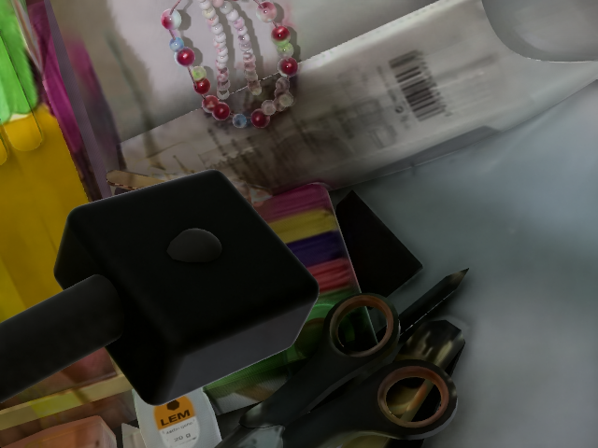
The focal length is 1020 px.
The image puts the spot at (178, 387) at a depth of 20.6 centimetres.
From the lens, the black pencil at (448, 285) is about 44.3 centimetres away.
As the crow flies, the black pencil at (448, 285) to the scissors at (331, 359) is 7.0 centimetres.
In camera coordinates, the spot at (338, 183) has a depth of 50.5 centimetres.
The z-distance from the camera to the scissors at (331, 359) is 40.6 centimetres.
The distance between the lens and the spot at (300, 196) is 47.9 centimetres.
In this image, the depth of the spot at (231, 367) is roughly 21.6 centimetres.
